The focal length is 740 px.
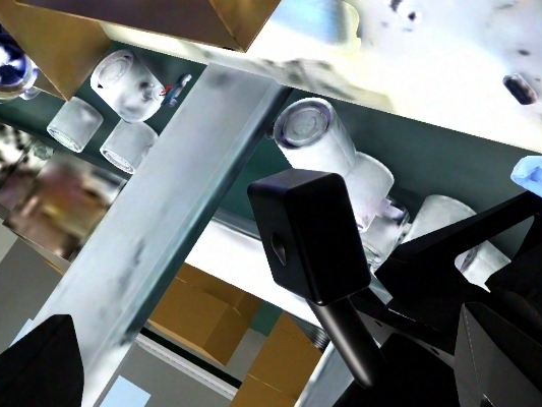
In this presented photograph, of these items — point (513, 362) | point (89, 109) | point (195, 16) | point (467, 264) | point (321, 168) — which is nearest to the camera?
point (513, 362)

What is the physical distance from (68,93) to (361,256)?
468mm

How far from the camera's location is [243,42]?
0.392 metres

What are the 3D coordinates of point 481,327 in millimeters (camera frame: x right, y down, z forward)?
(30, 17, 104)

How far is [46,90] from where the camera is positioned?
667 millimetres

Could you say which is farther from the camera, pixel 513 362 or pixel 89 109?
pixel 89 109

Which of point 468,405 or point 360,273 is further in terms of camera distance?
point 360,273

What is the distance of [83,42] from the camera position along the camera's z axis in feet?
2.117

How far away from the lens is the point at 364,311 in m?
0.307

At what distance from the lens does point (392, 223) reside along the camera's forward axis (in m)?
0.684

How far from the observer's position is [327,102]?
587 mm

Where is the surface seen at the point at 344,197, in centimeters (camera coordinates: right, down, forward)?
(2.4, -0.2, 24.4)

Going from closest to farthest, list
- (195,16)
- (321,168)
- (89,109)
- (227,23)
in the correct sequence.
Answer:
(227,23) → (195,16) → (321,168) → (89,109)

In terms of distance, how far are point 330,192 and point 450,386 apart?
0.277ft

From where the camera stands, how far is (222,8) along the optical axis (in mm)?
372

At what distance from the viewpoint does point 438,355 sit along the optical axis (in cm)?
26.5

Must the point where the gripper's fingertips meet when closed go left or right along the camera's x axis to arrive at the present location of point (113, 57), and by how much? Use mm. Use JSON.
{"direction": "left", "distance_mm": 155}

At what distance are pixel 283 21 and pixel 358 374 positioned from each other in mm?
260

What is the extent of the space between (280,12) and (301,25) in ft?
0.051

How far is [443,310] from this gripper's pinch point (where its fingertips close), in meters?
0.163

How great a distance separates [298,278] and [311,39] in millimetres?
245

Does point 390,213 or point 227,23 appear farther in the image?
point 390,213

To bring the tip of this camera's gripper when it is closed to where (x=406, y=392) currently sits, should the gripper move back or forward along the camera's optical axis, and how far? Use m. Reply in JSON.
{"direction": "forward", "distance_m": 0.147}

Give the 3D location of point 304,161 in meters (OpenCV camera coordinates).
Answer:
(0.026, -0.033, 0.584)

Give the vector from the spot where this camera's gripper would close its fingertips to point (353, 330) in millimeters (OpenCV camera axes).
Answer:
(30, 24, 147)

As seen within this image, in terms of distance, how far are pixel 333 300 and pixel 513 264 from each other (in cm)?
6.9

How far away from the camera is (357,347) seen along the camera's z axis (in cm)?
26.7
